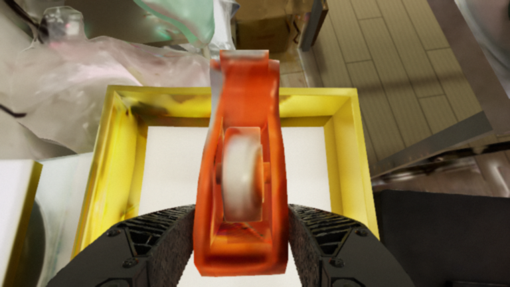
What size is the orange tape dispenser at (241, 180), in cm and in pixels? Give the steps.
Actual size ≈ 13.0 cm
Edge pixels: (241, 49), (241, 276)
Size in pixels = 276 − 49 = 227 px
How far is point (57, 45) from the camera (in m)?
0.516
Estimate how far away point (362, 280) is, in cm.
6.8
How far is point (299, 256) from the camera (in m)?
0.106
